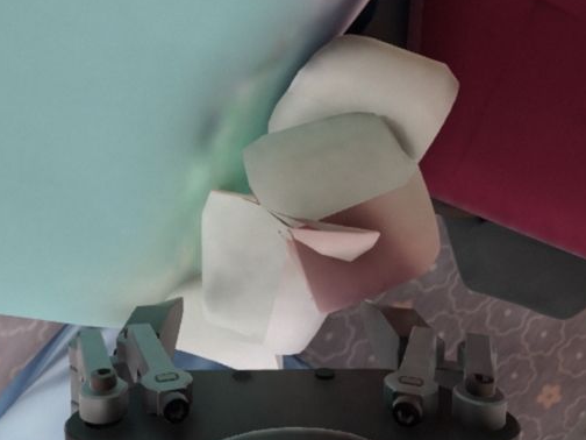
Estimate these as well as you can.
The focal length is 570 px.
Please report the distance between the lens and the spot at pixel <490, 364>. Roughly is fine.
Approx. 5 inches
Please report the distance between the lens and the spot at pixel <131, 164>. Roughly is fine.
Approx. 9 inches
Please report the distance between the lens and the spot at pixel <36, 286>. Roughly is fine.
Approx. 9 inches
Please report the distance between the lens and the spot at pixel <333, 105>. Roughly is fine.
Approx. 9 inches
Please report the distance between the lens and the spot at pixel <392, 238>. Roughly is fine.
Approx. 8 inches
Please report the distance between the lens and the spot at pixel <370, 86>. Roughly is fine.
Approx. 9 inches
